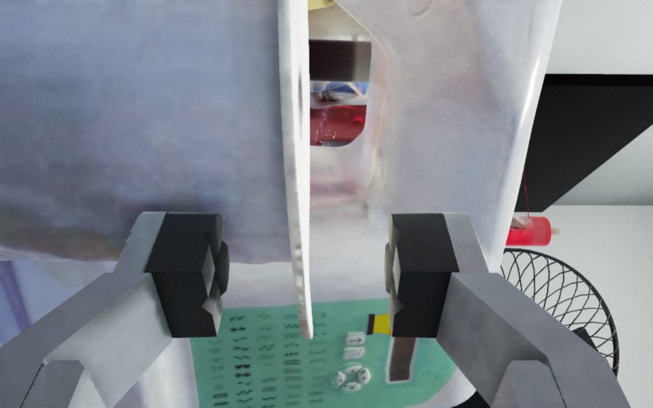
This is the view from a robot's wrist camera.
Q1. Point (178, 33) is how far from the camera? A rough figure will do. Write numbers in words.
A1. Nine centimetres.

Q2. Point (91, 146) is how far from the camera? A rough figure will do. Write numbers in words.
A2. Ten centimetres.

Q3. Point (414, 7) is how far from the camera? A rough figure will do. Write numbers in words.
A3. Twenty-four centimetres.

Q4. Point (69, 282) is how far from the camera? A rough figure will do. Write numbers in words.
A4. Twenty-five centimetres.

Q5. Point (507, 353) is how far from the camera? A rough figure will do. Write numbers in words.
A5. Seven centimetres.

